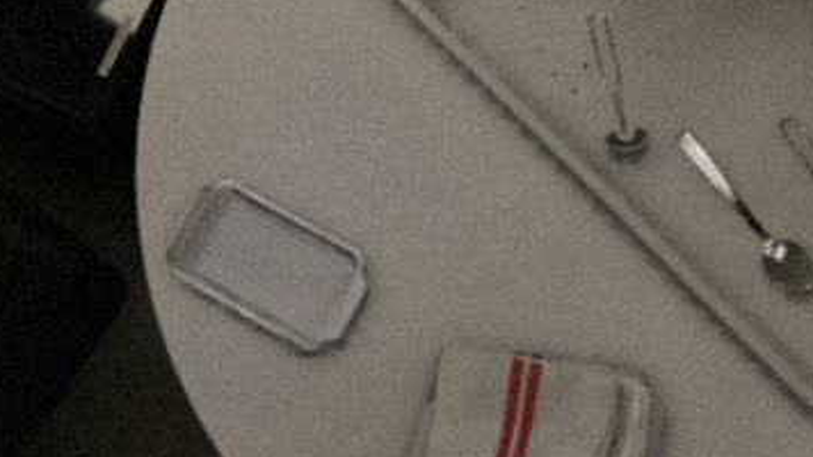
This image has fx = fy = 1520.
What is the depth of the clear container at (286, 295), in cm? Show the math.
Real span ≈ 14.9 cm
Edge pixels: (182, 219), (333, 305)
Span in the image = √((333 − 182)² + (305 − 219)²) = 174 px
Distance from the camera = focal length × real span / span in the image = 1520 × 14.9 / 174 = 130.2 cm
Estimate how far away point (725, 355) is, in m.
1.27
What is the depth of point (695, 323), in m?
1.28
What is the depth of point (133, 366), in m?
2.07
